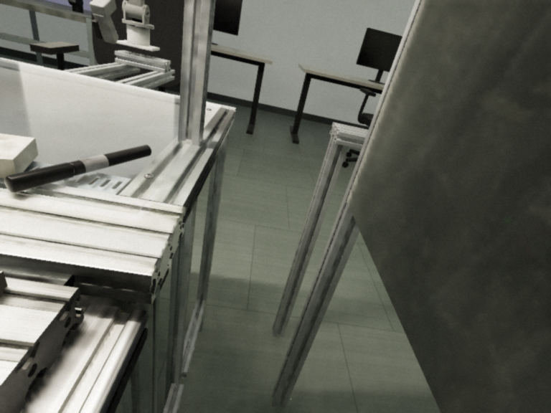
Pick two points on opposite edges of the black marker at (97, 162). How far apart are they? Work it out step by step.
Actual span ≈ 13.6 cm
Endpoints: (5, 185), (151, 149)
Span in the image = √((151 − 5)² + (185 − 149)²) = 150 px
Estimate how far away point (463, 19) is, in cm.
28.8
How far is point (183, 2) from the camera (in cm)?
146.8
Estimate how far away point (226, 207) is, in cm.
175.4
